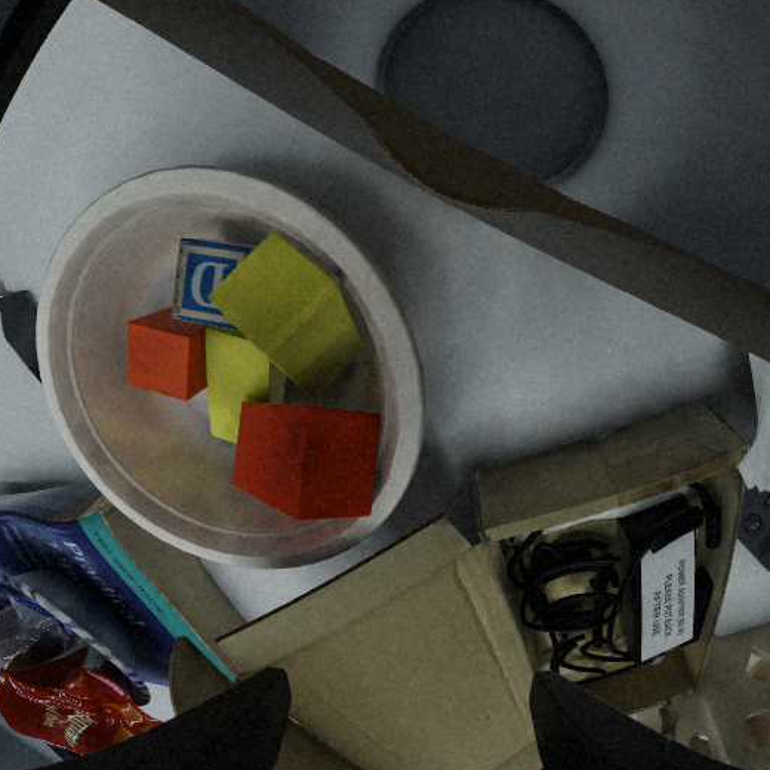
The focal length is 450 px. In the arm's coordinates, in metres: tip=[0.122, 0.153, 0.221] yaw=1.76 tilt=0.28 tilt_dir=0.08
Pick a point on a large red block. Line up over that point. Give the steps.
Large red block: at (317, 440)
Spot straight below the gripper: (424, 398)
Error right in the picture ≈ -0.031 m
Error up in the picture ≈ 0.019 m (measured in the arm's xy plane; from this camera angle, the point appears below the landing spot)
Picture right, in the arm's axes = (cos(yaw), sin(yaw)) = (cos(1.76), sin(1.76)) = (-0.188, 0.982)
Picture up, in the arm's axes = (-sin(yaw), cos(yaw)) = (-0.982, -0.188)
Move = error right × picture right + error up × picture up = -0.031 × (-0.188, 0.982) + 0.019 × (-0.982, -0.188) = (-0.013, -0.034) m
New position = tip + move = (0.122, 0.153) + (-0.013, -0.034) = (0.109, 0.119) m
Length of the move = √((-0.013)² + (-0.034)²) = 0.036 m
Lined up before moving (within 0.02 m)? 0.036 ≥ 0.02, so no
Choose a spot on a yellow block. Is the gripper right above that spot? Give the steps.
Yellow block: at (296, 302)
Spot straight below the gripper: (424, 398)
Error right in the picture ≈ -0.034 m
Error up in the picture ≈ 0.061 m
Picture right, in the arm's axes = (cos(yaw), sin(yaw)) = (cos(1.76), sin(1.76)) = (-0.188, 0.982)
Picture up, in the arm's axes = (-sin(yaw), cos(yaw)) = (-0.982, -0.188)
Move = error right × picture right + error up × picture up = -0.034 × (-0.188, 0.982) + 0.061 × (-0.982, -0.188) = (-0.054, -0.045) m
New position = tip + move = (0.122, 0.153) + (-0.054, -0.045) = (0.068, 0.108) m
Length of the move = √((-0.054)² + (-0.045)²) = 0.070 m
Lined up (within 0.02 m)? 0.070 ≥ 0.02, so no
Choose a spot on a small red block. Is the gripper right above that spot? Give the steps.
Small red block: at (173, 373)
Spot straight below the gripper: (424, 398)
Error right in the picture ≈ -0.096 m
Error up in the picture ≈ 0.029 m
Picture right, in the arm's axes = (cos(yaw), sin(yaw)) = (cos(1.76), sin(1.76)) = (-0.188, 0.982)
Picture up, in the arm's axes = (-sin(yaw), cos(yaw)) = (-0.982, -0.188)
Move = error right × picture right + error up × picture up = -0.096 × (-0.188, 0.982) + 0.029 × (-0.982, -0.188) = (-0.010, -0.100) m
New position = tip + move = (0.122, 0.153) + (-0.010, -0.100) = (0.112, 0.053) m
Length of the move = √((-0.010)² + (-0.100)²) = 0.100 m
Lined up (within 0.02 m)? 0.100 ≥ 0.02, so no
